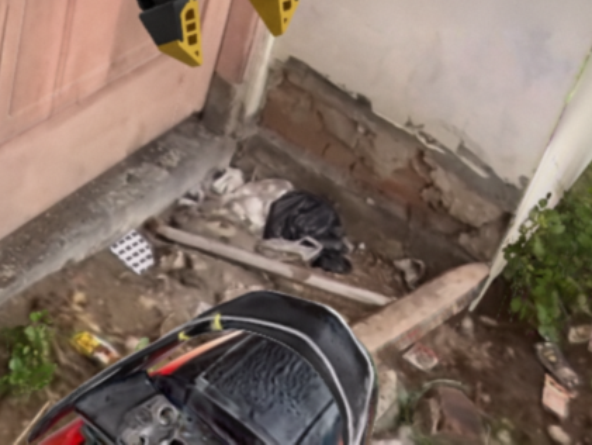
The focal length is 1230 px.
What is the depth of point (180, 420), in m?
1.093
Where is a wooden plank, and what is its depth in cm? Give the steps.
Location: (409, 321)
Edge pixels: (416, 288), (437, 325)
Span in the image = sqrt((437 - 416)^2 + (325 - 288)^2) = 43 px
Physical span: about 8.3 cm
Depth = focal length * physical span / span in the image = 1230 * 8.3 / 43 = 237.4 cm
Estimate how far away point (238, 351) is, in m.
1.122
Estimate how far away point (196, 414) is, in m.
1.100
